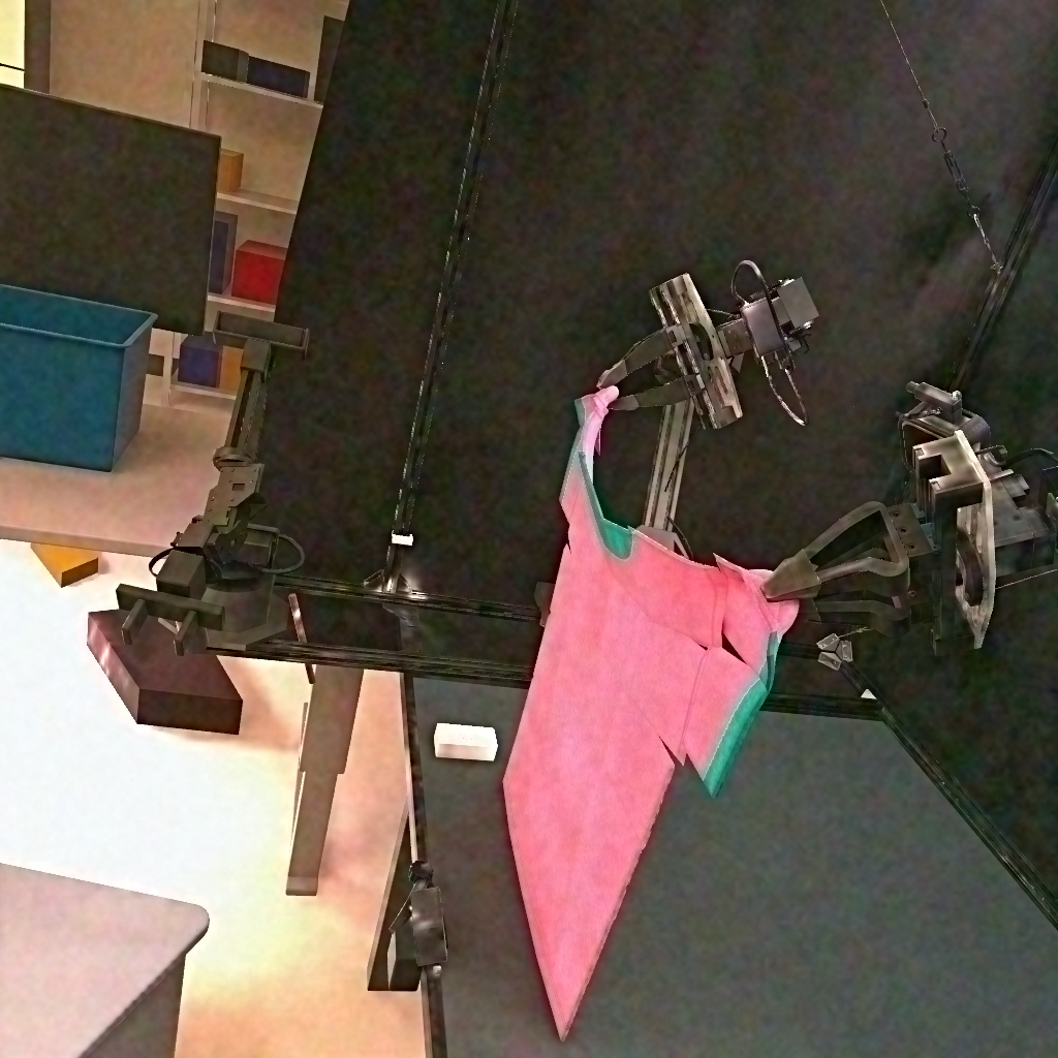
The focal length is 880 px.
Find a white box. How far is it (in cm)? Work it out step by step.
Location: (472, 739)
Edges: (434, 739), (496, 745)
Apparent size = sqrt((496 - 434)^2 + (745 - 739)^2) = 62 px
Actual size: about 7.3 cm
Depth = focal length * actual size / apparent size = 880 * 7.3 / 62 = 103.6 cm
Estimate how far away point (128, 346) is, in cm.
145.5
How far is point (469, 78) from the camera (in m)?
1.04
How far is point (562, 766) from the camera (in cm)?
78.9
